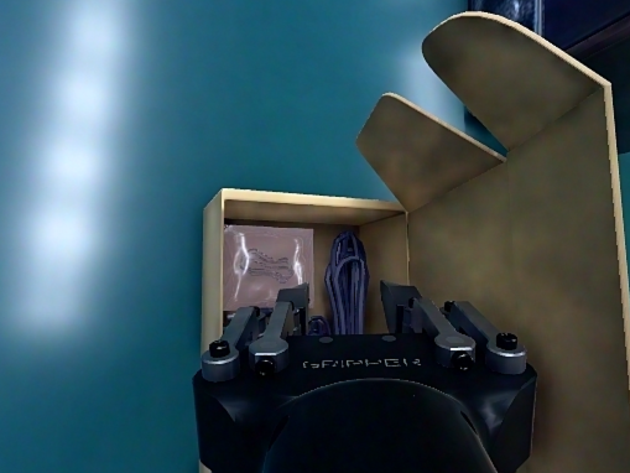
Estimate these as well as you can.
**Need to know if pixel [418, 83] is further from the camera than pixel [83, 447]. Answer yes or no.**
Yes.

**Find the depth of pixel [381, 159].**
~20.5 centimetres.

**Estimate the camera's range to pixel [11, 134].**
~21.8 centimetres.

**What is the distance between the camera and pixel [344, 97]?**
~29.4 centimetres.

